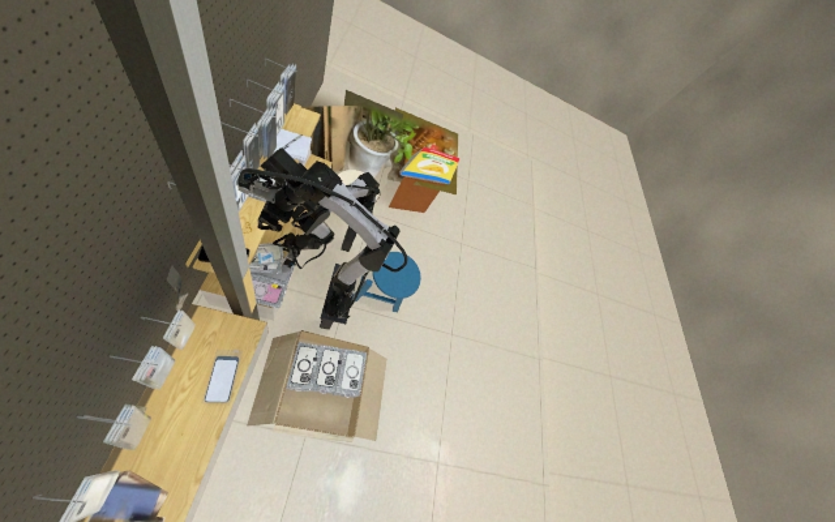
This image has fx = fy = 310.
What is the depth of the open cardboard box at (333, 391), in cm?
137.2
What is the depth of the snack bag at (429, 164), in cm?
189.2
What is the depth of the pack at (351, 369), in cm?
130.5
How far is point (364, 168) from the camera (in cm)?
194.9
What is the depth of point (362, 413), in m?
1.34
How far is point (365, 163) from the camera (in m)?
1.90
